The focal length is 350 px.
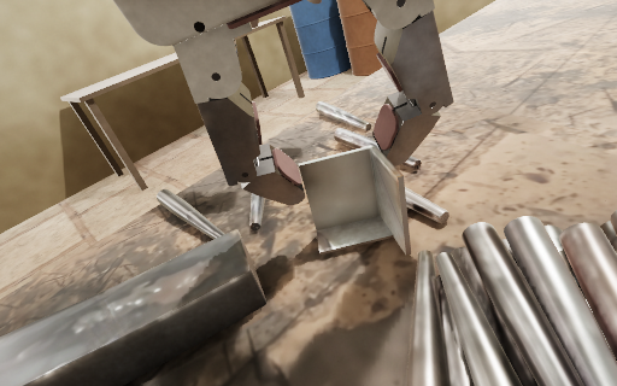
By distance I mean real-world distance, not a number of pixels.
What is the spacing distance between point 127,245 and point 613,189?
0.50 metres

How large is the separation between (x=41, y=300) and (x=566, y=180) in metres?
0.54

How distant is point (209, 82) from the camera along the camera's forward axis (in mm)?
194

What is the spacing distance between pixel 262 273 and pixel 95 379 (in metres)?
0.14

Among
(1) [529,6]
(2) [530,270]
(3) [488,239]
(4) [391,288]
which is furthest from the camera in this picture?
(1) [529,6]

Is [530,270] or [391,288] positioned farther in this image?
[391,288]

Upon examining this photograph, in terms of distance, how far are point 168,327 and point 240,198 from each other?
0.22 meters

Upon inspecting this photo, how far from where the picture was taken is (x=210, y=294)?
25.6 centimetres

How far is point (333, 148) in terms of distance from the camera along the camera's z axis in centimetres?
49.2

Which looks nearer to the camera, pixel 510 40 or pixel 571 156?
pixel 571 156

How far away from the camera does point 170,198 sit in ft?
1.48

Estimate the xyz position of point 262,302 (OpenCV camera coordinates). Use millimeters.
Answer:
(-37, 88, 278)

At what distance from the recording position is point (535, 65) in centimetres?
53.3

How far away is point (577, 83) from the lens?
1.457 feet

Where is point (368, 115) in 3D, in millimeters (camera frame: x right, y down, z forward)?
(97, -126, 561)

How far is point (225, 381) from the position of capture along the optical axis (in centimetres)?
23.3

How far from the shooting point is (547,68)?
512 millimetres
